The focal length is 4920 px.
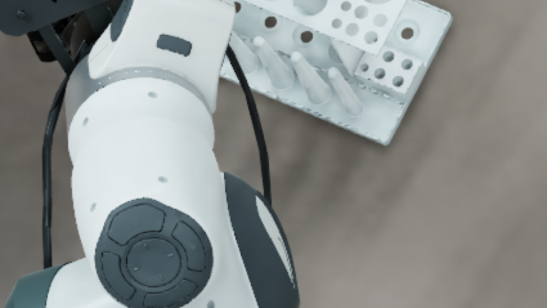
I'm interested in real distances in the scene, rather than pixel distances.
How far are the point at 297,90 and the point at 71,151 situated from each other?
38.9 cm

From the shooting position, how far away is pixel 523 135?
10.699 feet

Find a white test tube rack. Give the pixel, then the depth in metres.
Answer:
(355,99), 3.273 metres

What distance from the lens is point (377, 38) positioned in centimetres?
330.6

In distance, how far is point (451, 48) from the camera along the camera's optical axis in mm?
3296

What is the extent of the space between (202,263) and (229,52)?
233 millimetres

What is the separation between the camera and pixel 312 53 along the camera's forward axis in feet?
10.873

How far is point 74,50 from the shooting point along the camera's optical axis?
3.015 meters

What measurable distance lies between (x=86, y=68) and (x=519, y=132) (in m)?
0.411

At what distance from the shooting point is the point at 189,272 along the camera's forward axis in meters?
2.851

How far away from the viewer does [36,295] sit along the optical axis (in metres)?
2.942

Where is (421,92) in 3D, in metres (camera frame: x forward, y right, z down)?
(3.290, 0.099, -0.041)

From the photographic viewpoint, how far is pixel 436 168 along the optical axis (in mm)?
3268

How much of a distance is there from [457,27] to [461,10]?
0.48 inches

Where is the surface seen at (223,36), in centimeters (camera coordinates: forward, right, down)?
(294.6, -3.0, -7.0)
